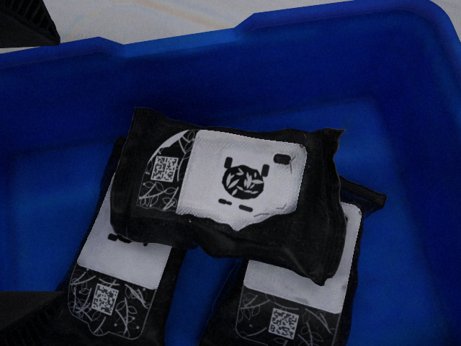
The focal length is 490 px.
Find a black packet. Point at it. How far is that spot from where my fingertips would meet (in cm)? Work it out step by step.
Where the fingertips would meet: pixel (51, 169), depth ≈ 19.5 cm
Black packet: pixel (278, 171), depth ≈ 26.5 cm
Ahead = object depth - fingertip depth = 26.5 - 19.5 = 7.0 cm
Right of the fingertips ≈ 9.7 cm
Down from the fingertips ≈ 0.0 cm
Total distance = √(ahead² + right² + down²) = √(7.0² + 9.7² + 0.0²) = 12.0 cm
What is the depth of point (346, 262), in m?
0.272
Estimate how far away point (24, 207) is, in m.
0.332
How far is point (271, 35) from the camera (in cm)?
29.5
